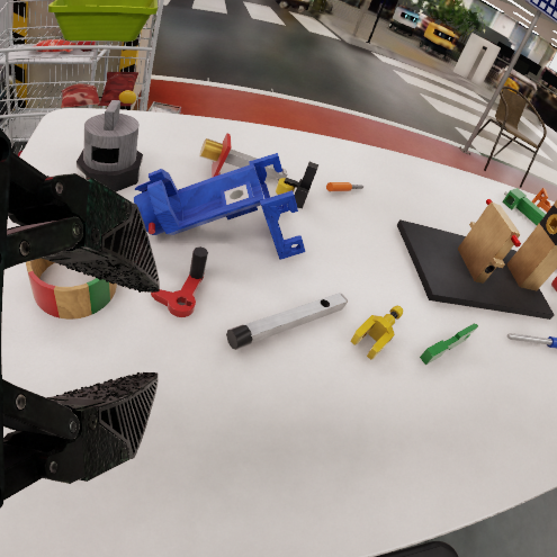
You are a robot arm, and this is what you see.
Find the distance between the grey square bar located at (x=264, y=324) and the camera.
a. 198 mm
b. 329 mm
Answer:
b
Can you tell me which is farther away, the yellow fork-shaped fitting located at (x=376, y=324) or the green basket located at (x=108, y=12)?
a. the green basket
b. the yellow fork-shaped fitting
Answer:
a
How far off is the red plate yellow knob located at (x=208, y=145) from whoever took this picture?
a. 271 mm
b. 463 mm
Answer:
b
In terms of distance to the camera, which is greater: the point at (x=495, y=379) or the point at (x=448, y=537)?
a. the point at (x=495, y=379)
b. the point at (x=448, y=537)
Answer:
b
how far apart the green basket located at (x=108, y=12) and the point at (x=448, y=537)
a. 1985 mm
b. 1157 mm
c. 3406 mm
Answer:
a
